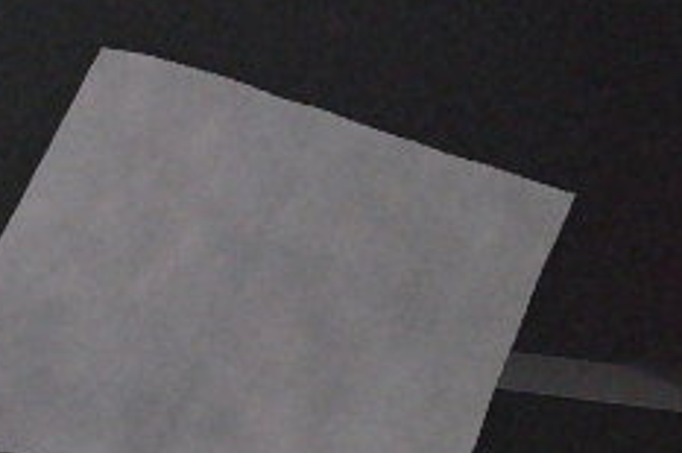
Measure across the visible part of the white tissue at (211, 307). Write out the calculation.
Physical size ≈ 10.4 cm
Endpoints: (6, 226), (485, 415)
Size in pixels = √((485 − 6)² + (415 − 226)²) = 515 px
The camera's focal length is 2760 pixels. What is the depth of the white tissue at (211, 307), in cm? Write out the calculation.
Distance from the camera = focal length × physical size / size in pixels = 2760 × 10.4 / 515 = 55.7 cm
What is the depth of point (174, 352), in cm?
53.8
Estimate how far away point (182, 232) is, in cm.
55.8
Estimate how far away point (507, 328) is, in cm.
54.2
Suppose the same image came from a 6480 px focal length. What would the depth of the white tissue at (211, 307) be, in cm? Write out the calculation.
Distance from the camera = focal length × physical size / size in pixels = 6480 × 10.4 / 515 = 130.9 cm
